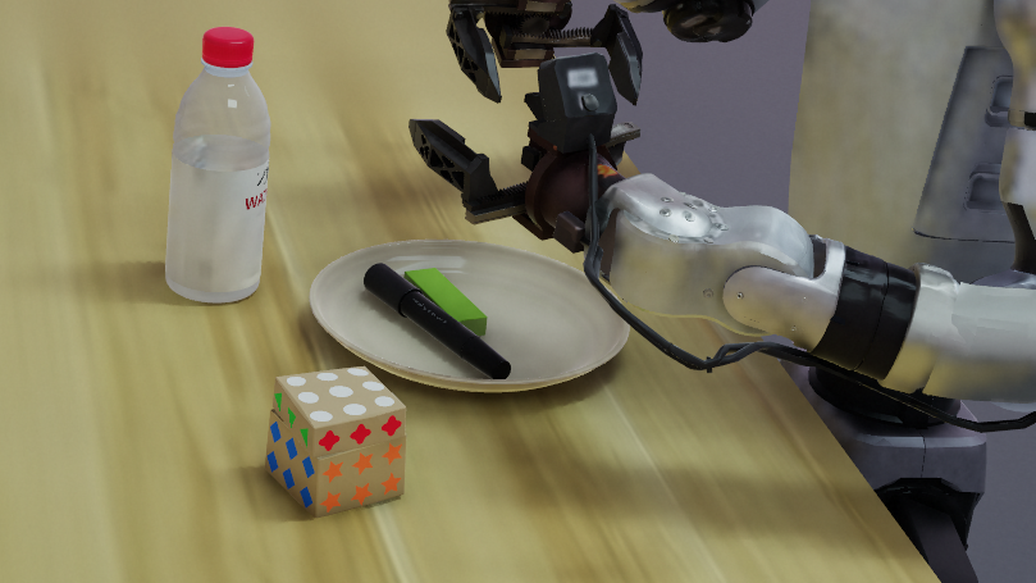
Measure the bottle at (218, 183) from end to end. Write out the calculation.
True size ≈ 14.9 cm
Endpoints: (211, 302), (226, 68)
Apparent size = √((226 - 211)² + (302 - 68)²) = 234 px
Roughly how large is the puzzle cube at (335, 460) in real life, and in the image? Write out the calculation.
True size ≈ 7.6 cm
Endpoints: (332, 370), (338, 512)
Apparent size = √((338 - 332)² + (512 - 370)²) = 142 px
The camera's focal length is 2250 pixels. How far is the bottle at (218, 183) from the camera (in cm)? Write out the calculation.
Distance = focal length × true size / apparent size = 2250 × 14.9 / 234 = 143.3 cm
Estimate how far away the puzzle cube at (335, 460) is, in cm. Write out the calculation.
Distance = focal length × true size / apparent size = 2250 × 7.6 / 142 = 120.4 cm
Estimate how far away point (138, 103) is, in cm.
170.9
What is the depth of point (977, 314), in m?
1.16
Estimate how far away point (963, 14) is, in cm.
123.4
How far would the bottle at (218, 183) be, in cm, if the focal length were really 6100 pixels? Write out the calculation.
Distance = focal length × true size / apparent size = 6100 × 14.9 / 234 = 388.4 cm
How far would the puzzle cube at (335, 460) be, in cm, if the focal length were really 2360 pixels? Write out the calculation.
Distance = focal length × true size / apparent size = 2360 × 7.6 / 142 = 126.3 cm
